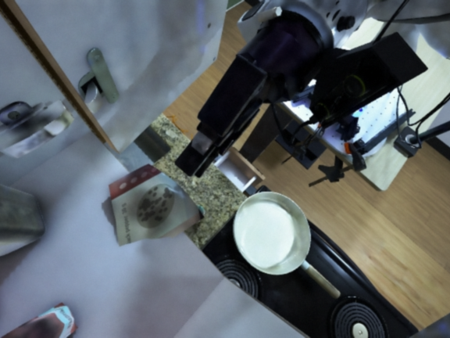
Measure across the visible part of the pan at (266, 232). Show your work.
Actual size: about 23.6 cm
Edge pixels: (252, 265), (310, 239)
Size in the image = sqrt((310 - 252)^2 + (265 - 239)^2) = 64 px
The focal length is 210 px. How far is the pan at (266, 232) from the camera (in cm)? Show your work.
Depth = focal length * actual size / size in the image = 210 * 23.6 / 64 = 77.4 cm
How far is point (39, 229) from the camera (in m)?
0.203
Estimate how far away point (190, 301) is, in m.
0.206
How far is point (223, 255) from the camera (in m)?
0.784
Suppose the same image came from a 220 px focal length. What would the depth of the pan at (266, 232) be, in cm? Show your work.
Depth = focal length * actual size / size in the image = 220 * 23.6 / 64 = 81.1 cm
